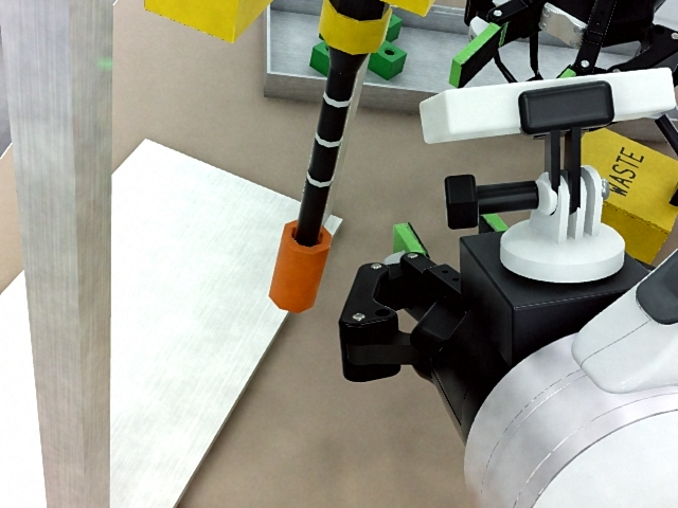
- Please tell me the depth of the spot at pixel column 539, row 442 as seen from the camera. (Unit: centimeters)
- The camera is 25.0 cm from the spot at pixel column 539, row 442.
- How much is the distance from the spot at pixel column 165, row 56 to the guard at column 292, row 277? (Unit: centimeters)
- I'd say 40.0 cm.
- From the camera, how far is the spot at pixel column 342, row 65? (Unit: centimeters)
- The spot at pixel column 342, row 65 sits about 39.5 cm away.
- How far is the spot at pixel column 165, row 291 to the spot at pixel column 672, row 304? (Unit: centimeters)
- About 42.2 cm, straight-line.
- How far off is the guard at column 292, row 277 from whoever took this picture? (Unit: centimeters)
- Depth: 48.8 cm.
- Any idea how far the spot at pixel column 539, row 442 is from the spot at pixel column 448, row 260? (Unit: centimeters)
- It comes to 45.7 cm.
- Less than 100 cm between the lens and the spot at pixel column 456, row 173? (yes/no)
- yes
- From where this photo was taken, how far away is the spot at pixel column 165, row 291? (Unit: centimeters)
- Approximately 62.2 cm.
